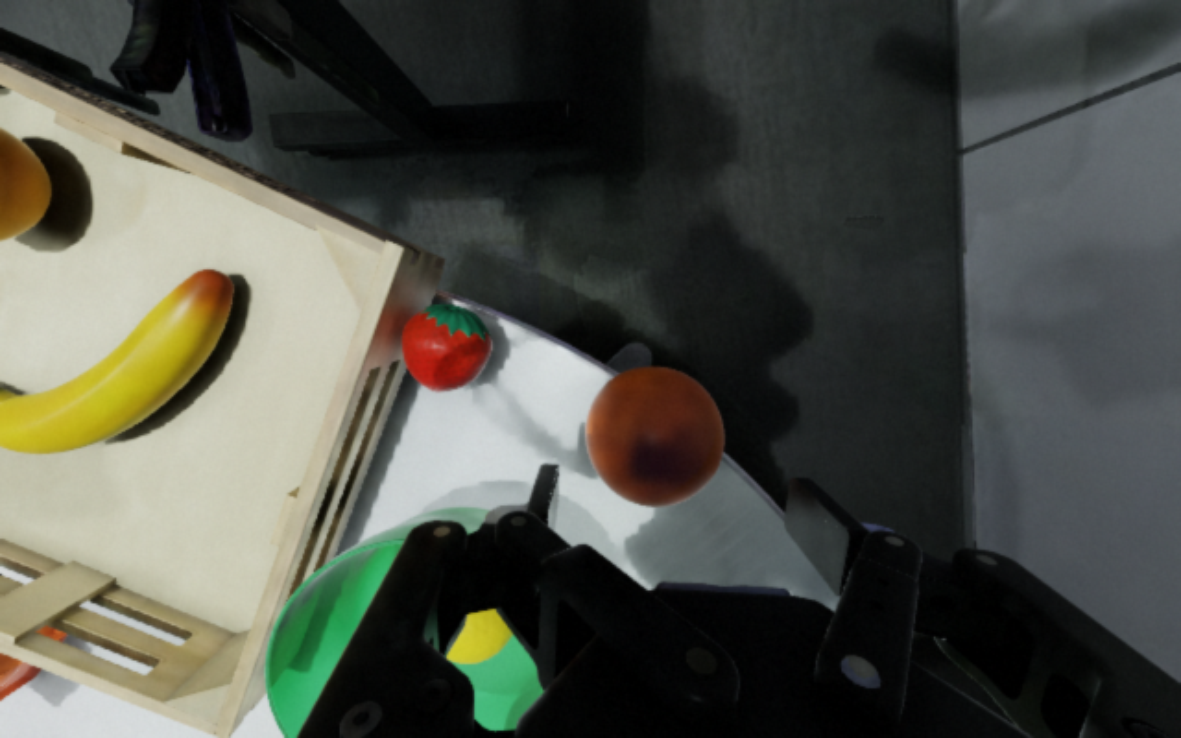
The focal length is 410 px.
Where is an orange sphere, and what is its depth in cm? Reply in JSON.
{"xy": [676, 436], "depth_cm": 18.0}
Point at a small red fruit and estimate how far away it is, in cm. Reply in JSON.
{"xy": [436, 358], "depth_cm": 20.4}
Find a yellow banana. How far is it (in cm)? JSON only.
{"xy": [37, 421], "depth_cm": 21.7}
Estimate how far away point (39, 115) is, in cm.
22.5
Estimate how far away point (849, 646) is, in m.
0.071
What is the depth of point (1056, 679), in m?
0.082
